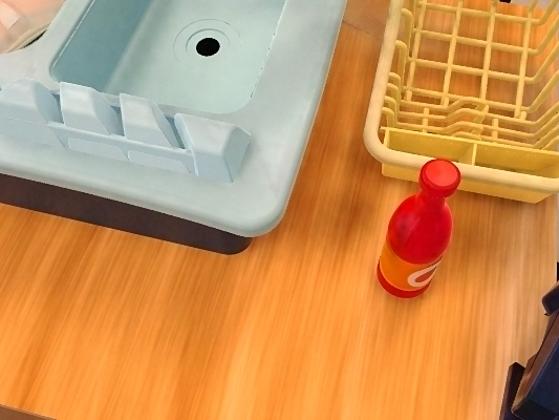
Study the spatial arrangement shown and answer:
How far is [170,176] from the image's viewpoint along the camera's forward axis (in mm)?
278

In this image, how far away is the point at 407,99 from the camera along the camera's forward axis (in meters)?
0.387

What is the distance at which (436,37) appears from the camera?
419 millimetres

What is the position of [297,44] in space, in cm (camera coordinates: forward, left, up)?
(32.2, -1.0, 9.5)

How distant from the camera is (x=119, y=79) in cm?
38.0

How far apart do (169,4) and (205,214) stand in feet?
0.714

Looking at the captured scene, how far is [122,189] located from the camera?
0.276m

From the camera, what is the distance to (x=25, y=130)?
0.286 meters

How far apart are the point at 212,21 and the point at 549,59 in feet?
0.776

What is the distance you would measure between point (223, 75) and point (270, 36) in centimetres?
4.8

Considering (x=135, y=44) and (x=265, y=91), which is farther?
(x=135, y=44)

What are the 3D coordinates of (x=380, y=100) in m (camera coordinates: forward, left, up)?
(0.343, -0.062, 0.067)

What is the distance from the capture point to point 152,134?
0.270 m

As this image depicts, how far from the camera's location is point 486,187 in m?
0.352

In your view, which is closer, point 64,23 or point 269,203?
point 269,203

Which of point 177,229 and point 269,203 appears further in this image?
point 177,229

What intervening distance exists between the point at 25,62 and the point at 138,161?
0.323 feet
